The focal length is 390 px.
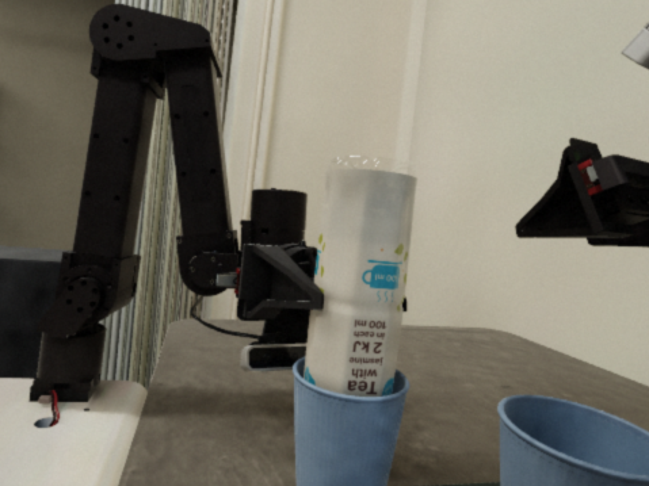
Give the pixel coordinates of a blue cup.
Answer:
[359, 433]

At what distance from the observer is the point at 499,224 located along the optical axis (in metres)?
1.036

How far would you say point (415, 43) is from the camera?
4.895 feet

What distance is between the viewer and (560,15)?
0.907m

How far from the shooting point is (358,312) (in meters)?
0.251

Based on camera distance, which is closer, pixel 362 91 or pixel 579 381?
pixel 579 381

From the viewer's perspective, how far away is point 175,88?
0.390 meters

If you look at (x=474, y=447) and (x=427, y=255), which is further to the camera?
(x=427, y=255)

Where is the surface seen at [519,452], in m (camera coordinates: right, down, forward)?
(0.102, 0.110, 0.219)

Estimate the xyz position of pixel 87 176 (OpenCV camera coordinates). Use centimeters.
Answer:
(-24.4, -6.9, 38.4)

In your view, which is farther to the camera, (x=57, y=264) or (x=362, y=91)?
(x=57, y=264)

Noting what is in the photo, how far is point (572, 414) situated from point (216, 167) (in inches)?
14.00

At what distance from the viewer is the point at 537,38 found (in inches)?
38.01

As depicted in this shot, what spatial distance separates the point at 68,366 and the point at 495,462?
43.3 cm

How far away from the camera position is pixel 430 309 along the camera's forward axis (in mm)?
1296

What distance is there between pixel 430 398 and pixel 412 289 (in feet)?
2.946

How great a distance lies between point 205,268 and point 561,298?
76.9cm

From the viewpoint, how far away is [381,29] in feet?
4.749
